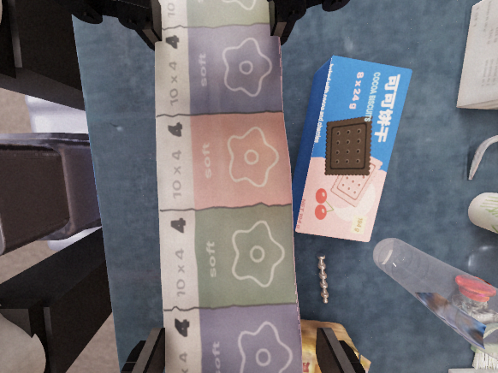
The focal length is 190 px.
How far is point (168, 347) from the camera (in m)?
0.106
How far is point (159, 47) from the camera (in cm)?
11.5
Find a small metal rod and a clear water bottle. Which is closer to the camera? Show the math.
Small metal rod: pixel (322, 264), depth ≈ 28.7 cm
Clear water bottle: pixel (473, 306), depth ≈ 16.9 cm
Comparison: 16.9 < 28.7
Answer: clear water bottle
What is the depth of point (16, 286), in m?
0.351
